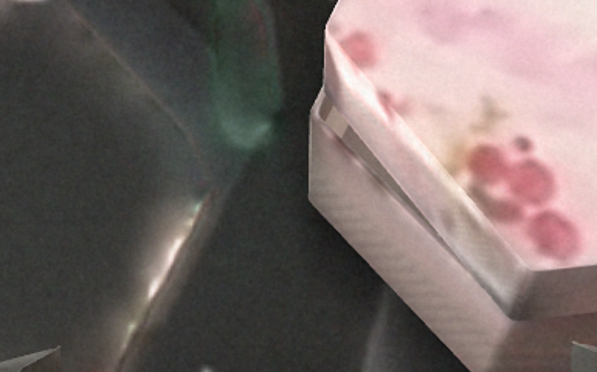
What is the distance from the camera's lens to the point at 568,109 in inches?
10.40

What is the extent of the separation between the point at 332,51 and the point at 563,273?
81mm

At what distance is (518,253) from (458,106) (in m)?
0.041

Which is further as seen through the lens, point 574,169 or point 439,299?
point 439,299

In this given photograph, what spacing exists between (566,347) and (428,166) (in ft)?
0.219

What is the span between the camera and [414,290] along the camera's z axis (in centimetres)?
30.5

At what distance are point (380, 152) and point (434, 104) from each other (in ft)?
0.083

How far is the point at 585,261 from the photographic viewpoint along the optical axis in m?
0.243

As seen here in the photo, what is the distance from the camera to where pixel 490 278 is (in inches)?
10.33

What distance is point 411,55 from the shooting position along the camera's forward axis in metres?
0.273

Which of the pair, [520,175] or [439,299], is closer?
[520,175]

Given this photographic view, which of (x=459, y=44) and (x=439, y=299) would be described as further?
(x=439, y=299)

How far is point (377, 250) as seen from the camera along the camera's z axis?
311mm

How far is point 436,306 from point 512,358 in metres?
0.025

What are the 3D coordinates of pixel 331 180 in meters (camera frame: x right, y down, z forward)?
(0.009, -0.002, 0.309)

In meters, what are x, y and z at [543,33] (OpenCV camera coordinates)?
(0.062, -0.039, 0.276)

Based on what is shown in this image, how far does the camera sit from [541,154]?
10.14 inches

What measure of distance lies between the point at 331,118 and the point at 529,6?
0.220ft

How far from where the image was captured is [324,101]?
0.300 m

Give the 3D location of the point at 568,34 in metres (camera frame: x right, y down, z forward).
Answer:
(0.068, -0.038, 0.276)

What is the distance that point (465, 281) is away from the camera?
27.4cm
